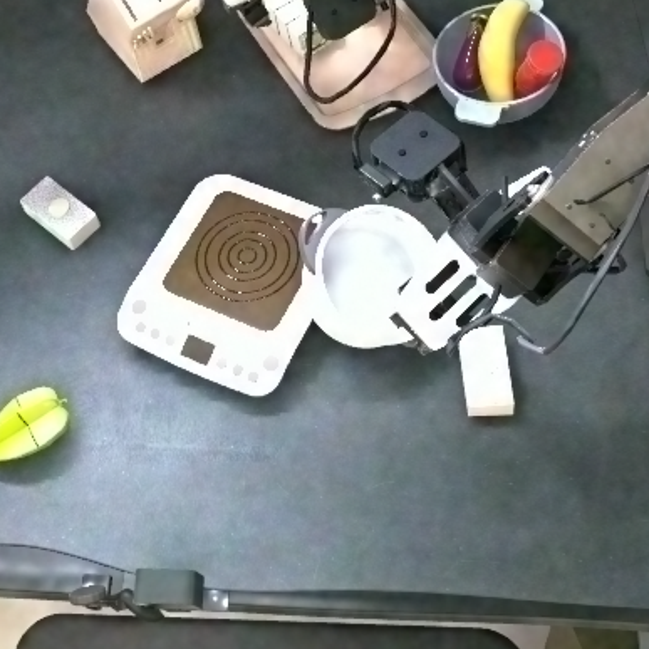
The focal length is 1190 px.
Q1. please estimate depth for the small white block @ <67, 208>
(in centimetres) A rough figure will do.
A1. 107

Q2. Could you estimate how far the toy stove @ <223, 233> is from the camera? (in centimetres) A rough figure will do.
A2. 103

Q3. How far does the camera sit from point <259, 418>? (in centimetres) A rough figure will do.
A3. 99

Q4. The white rectangular block @ <488, 366> is how far from the camera? (in centimetres) A rough figure will do.
A4. 96

Q5. Compute the depth of the yellow-green toy food @ <41, 410> in camera coordinates. (in centimetres) A rough figure will do.
A5. 96

Q6. how far away is the white rectangular block @ <488, 366> from the yellow-green toy food @ <41, 410>
(in centimetres) A rough figure will do.
A6. 36

